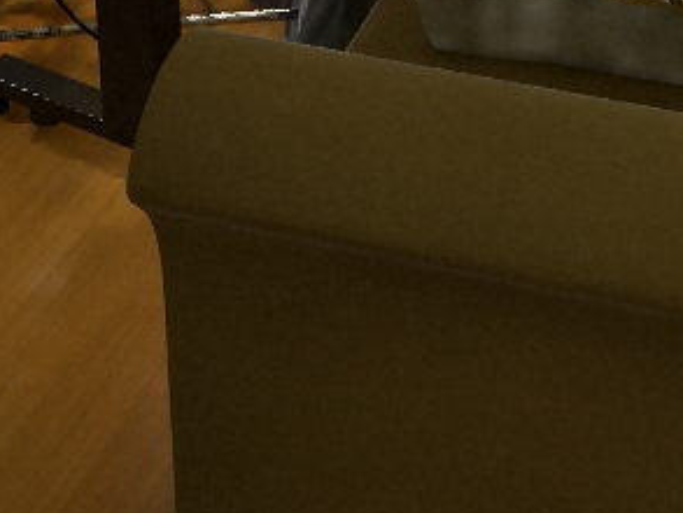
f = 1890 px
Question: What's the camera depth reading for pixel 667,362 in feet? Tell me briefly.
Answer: Somewhere near 5.4 feet.

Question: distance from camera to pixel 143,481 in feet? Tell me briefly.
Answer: 7.4 feet or so.

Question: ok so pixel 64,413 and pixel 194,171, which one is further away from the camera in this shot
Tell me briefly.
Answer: Looks like pixel 64,413.

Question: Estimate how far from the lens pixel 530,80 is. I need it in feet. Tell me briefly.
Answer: Depth: 6.9 feet.

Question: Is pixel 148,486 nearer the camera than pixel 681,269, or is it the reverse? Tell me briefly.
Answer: Pixel 681,269 is nearer the lens.

